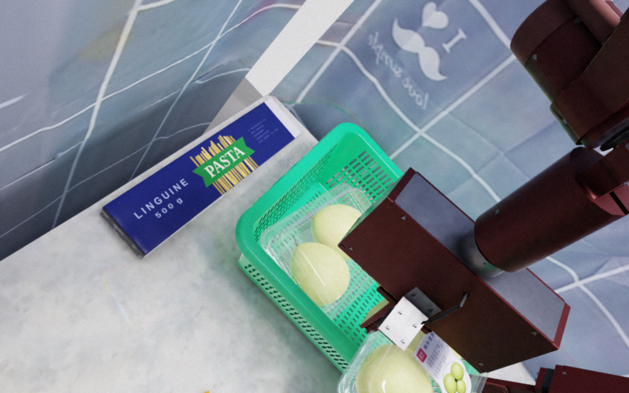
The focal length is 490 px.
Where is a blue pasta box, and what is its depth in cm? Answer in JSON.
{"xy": [211, 173], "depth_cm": 60.4}
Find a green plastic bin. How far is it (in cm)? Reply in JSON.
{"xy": [301, 182], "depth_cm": 60.9}
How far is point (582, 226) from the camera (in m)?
0.28
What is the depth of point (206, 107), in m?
0.83
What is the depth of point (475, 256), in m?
0.34
